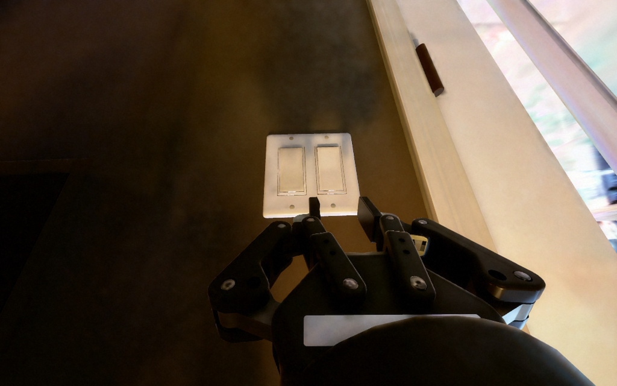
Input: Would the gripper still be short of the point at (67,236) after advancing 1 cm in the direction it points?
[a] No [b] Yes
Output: b
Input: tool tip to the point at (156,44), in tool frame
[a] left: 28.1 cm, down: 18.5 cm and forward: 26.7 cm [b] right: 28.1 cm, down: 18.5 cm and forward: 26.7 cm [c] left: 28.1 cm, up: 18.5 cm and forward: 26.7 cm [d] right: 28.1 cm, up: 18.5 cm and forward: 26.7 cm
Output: c
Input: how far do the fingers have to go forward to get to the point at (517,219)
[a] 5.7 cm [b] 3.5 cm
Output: b
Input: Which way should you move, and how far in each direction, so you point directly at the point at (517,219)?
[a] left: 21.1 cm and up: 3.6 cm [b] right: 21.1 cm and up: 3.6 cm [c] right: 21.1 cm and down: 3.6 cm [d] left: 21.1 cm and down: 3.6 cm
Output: c
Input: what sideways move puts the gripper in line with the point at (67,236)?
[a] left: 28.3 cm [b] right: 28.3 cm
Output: a
